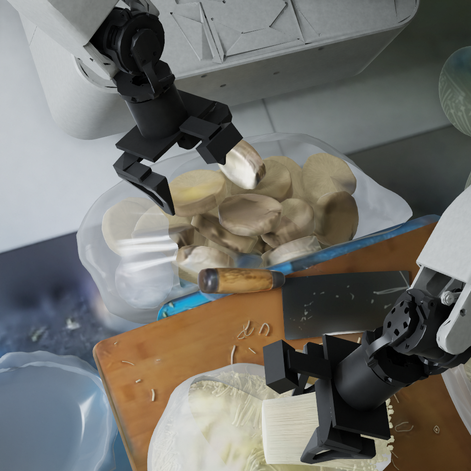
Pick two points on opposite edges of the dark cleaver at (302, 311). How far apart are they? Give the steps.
Actual size ≈ 7.8 cm
Endpoints: (302, 338), (303, 276)
Apparent size = √((303 − 302)² + (338 − 276)²) = 62 px
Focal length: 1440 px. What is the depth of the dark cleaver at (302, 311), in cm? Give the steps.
Distance = focal length × actual size ÷ apparent size = 1440 × 7.8 ÷ 62 = 181.2 cm
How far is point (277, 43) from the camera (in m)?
1.89
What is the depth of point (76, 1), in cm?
145.4
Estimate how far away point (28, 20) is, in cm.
196.2
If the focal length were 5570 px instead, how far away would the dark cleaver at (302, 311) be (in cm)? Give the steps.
Distance = focal length × actual size ÷ apparent size = 5570 × 7.8 ÷ 62 = 700.7 cm
